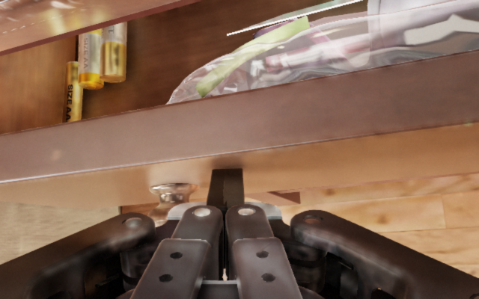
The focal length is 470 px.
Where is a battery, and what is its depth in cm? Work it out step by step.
Location: (108, 58)
Opposite edges: (100, 51), (126, 52)
Span in the image = sqrt((126 - 100)^2 + (52 - 51)^2) = 26 px
Real span: about 1.4 cm
Depth = focal length * real span / span in the image = 470 * 1.4 / 26 = 25.3 cm
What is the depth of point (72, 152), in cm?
17.3
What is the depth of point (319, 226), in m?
0.13
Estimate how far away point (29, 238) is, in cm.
65.1
